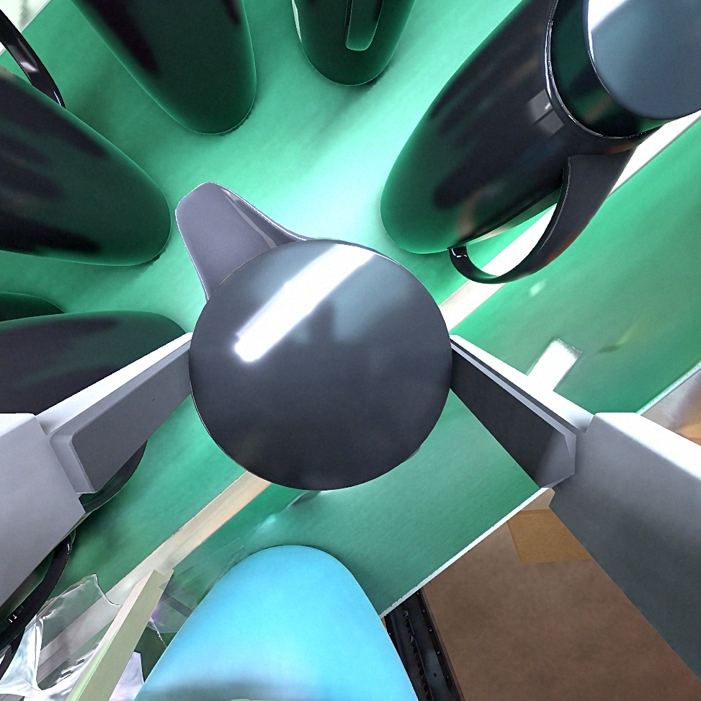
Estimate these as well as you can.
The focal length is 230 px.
> Homework: in the wrist camera image, how far above or below the gripper axis is the kettle seen at (60, 559)?
[a] down by 27.7 centimetres
[b] up by 27.7 centimetres
[a] down by 27.7 centimetres
> camera to the white rectangle seen at (549, 362) distance pls
[a] 35.0 centimetres
[b] 12.7 centimetres
[c] 21.0 centimetres
[d] 7.6 centimetres
[a] 35.0 centimetres
> what's the in-plane offset to the white rectangle seen at (549, 362) from the tool tip's line
[a] right by 33.4 centimetres; down by 12.5 centimetres
[b] left by 33.4 centimetres; up by 12.5 centimetres
[c] right by 33.4 centimetres; up by 12.5 centimetres
[d] left by 33.4 centimetres; down by 12.5 centimetres
[a] right by 33.4 centimetres; down by 12.5 centimetres
> Side offset from my fingertips to the kettle seen at (60, 559)?
[a] left by 28.6 centimetres
[b] right by 28.6 centimetres
[a] left by 28.6 centimetres
> How far ahead along the tool axis is the kettle seen at (60, 559) from the TCP?
[a] 2.7 centimetres
[b] 4.8 centimetres
[c] 8.6 centimetres
[c] 8.6 centimetres
